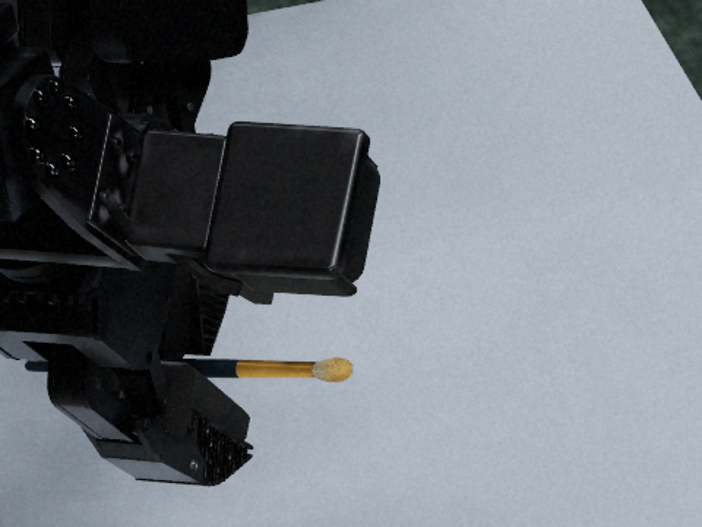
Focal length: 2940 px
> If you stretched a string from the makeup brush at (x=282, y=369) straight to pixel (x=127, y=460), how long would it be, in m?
0.109
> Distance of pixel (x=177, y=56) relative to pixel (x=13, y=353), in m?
0.186
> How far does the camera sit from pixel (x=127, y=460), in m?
1.058
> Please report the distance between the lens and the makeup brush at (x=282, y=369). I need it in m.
1.149
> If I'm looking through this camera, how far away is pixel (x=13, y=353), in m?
1.019
